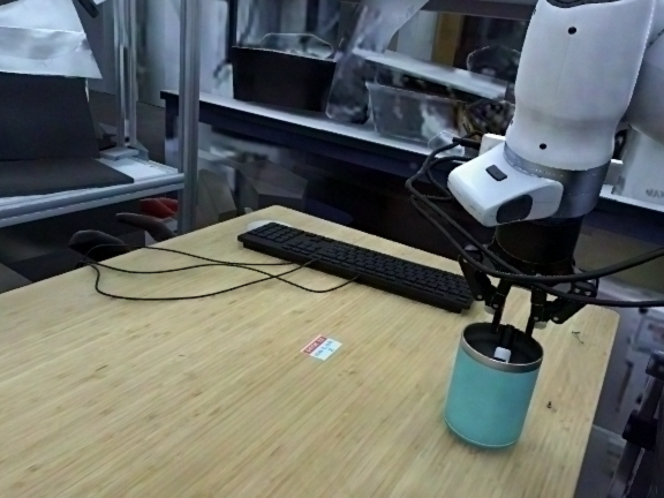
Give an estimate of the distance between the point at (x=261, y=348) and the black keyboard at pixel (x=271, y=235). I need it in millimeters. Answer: 363 mm
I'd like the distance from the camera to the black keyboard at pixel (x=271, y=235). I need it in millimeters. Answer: 1088 mm
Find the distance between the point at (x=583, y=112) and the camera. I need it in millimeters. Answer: 408 mm
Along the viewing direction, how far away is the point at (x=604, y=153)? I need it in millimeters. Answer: 438 mm
